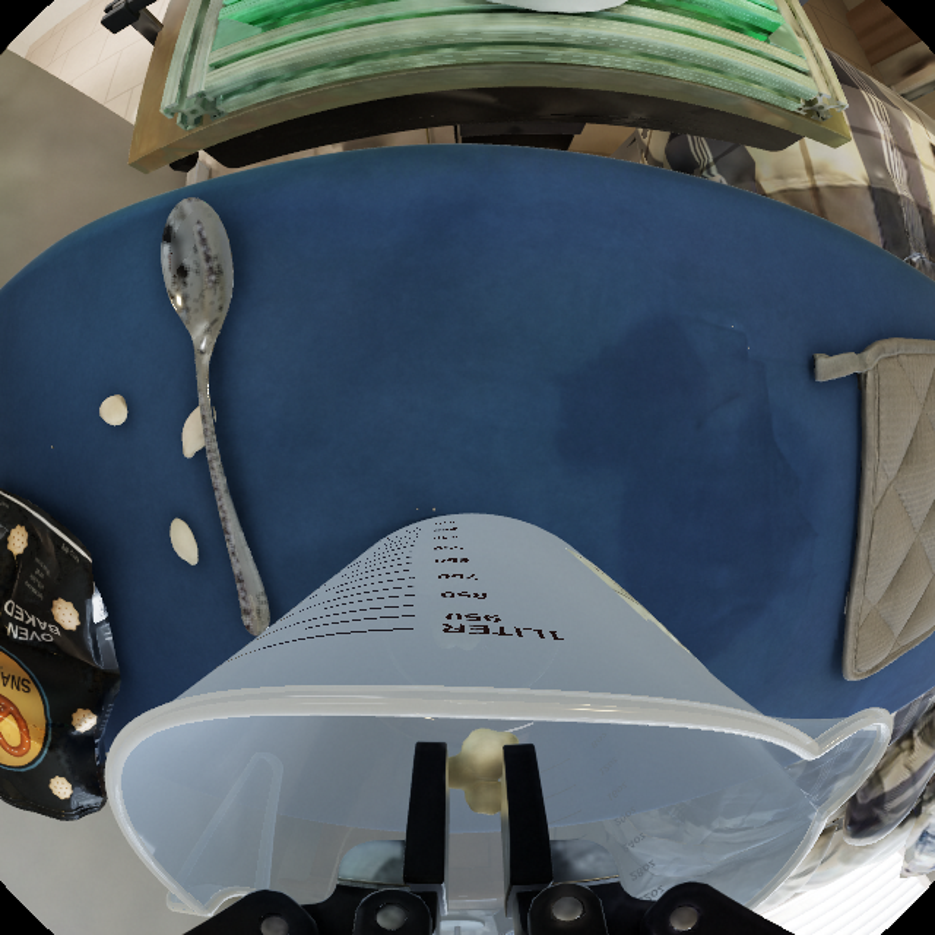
L/R offset to the silver spoon at 189,289 from the tips? (in cm) Reply in plain English.
The lateral offset of the silver spoon at 189,289 from the gripper fingertips is 11.1 cm to the left.
Teleop check — nudging the hand 4 cm forward, would it still be short of the silver spoon at 189,289? Yes or no?
Yes
For alignment with the silver spoon at 189,289, how much vertical motion in the tool frame does the gripper need? (in cm) Reply in plain English.
In the end effector frame, the vertical misalignment between the approach axis and the silver spoon at 189,289 is 12.8 cm up.
